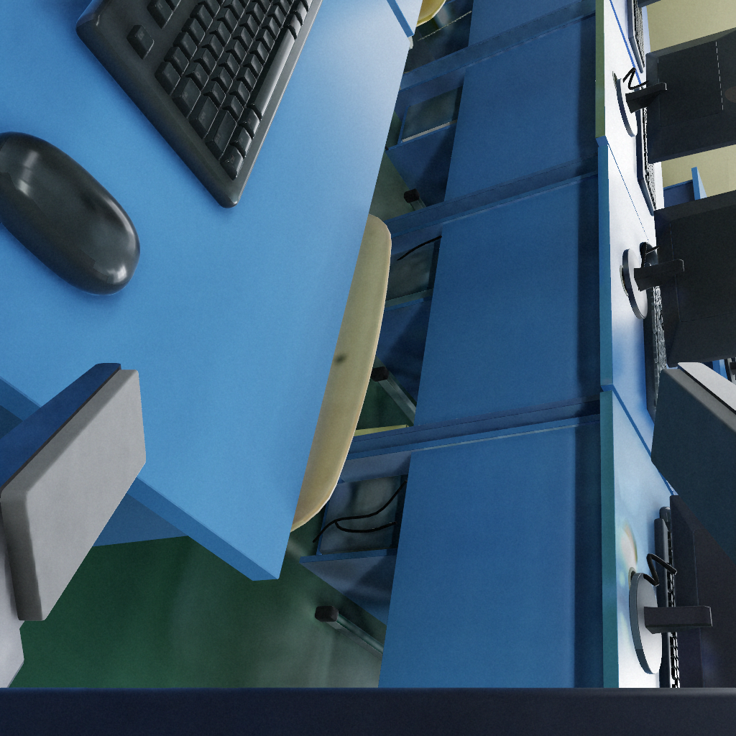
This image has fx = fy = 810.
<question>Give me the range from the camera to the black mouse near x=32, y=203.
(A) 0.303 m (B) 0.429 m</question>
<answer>(B) 0.429 m</answer>
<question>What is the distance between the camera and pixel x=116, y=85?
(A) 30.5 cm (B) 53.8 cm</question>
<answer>(B) 53.8 cm</answer>
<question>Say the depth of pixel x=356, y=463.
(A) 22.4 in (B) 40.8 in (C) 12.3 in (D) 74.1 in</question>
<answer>(D) 74.1 in</answer>
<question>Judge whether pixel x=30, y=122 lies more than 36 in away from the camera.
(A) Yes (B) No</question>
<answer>(B) No</answer>
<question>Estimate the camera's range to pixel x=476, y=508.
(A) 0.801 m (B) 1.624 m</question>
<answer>(B) 1.624 m</answer>
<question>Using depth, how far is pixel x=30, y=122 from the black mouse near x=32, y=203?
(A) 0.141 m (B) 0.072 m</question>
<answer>(B) 0.072 m</answer>
